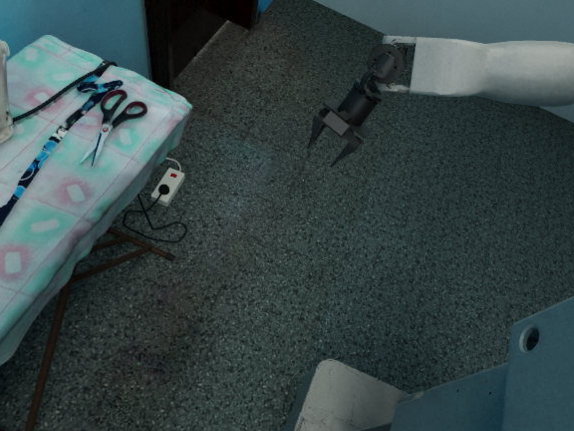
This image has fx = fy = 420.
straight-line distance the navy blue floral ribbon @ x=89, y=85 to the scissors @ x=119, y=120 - 0.12 m
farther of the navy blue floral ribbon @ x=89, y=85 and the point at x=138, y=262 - the point at x=138, y=262
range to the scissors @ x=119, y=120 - 0.88 m
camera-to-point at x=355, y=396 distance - 1.28 m
